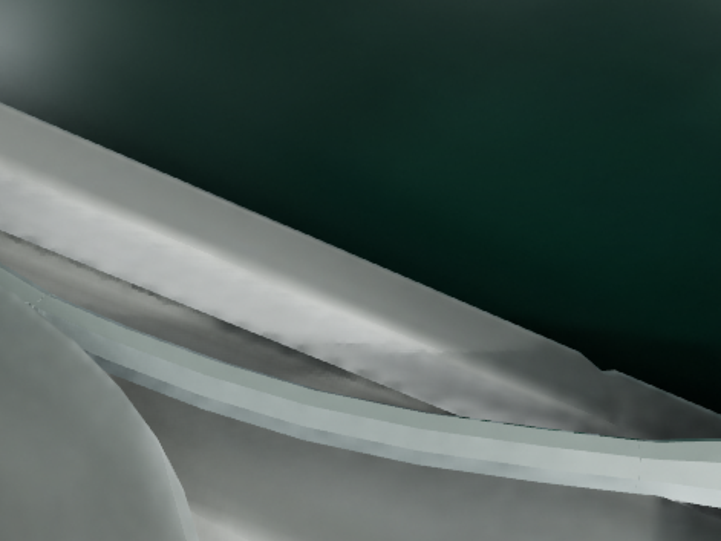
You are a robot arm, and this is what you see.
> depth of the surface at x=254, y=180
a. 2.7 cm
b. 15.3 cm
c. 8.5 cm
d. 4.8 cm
b
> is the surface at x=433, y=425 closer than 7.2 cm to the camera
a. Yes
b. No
b
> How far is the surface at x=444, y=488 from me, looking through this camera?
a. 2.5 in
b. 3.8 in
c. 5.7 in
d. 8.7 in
c
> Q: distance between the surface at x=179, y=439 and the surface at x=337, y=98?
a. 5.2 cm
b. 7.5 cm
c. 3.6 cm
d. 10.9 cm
c
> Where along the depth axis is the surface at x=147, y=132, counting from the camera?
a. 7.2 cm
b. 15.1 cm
b
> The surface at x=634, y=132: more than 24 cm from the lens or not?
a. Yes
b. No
b
